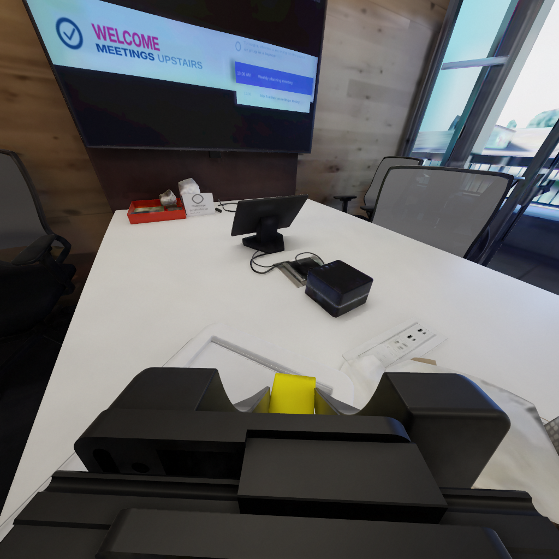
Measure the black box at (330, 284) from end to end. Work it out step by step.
Real size: about 15.9 cm
Edge pixels: (307, 272), (363, 303)
Size in pixels = sqrt((363 - 307)^2 + (303 - 272)^2) = 64 px
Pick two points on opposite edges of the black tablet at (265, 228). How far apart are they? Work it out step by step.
Real size: about 19.5 cm
Edge pixels: (260, 251), (273, 197)
Size in pixels = sqrt((273 - 260)^2 + (251 - 197)^2) = 56 px
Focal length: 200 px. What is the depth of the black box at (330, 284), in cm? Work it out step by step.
Distance from the camera = focal length * real size / size in pixels = 200 * 15.9 / 64 = 49.7 cm
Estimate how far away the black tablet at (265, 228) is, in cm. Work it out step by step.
Distance from the camera = focal length * real size / size in pixels = 200 * 19.5 / 56 = 69.6 cm
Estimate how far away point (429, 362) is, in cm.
31.3
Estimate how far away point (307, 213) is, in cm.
118.1
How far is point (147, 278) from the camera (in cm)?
57.9
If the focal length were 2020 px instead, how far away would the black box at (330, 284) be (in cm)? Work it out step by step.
Distance from the camera = focal length * real size / size in pixels = 2020 * 15.9 / 64 = 501.8 cm
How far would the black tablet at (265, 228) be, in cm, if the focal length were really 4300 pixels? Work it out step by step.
Distance from the camera = focal length * real size / size in pixels = 4300 * 19.5 / 56 = 1497.3 cm
